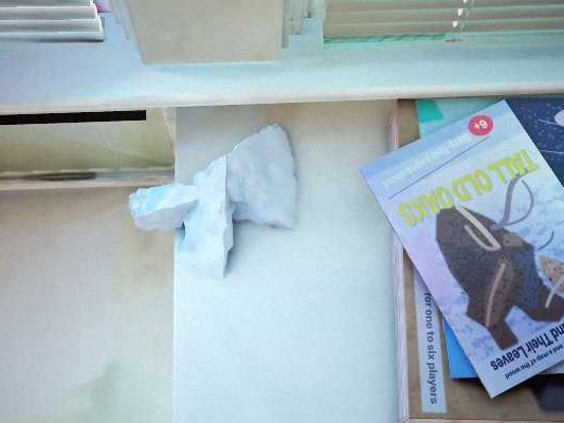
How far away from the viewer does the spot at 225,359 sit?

Approximately 666 mm

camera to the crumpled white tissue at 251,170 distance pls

Approximately 682 mm

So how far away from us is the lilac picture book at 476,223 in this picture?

Approximately 649 mm

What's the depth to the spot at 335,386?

Approximately 661 mm

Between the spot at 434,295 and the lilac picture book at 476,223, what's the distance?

Approximately 76 mm

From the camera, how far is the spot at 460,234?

Approximately 646 mm

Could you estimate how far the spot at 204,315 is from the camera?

Approximately 679 mm

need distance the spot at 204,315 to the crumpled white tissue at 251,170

Approximately 139 mm

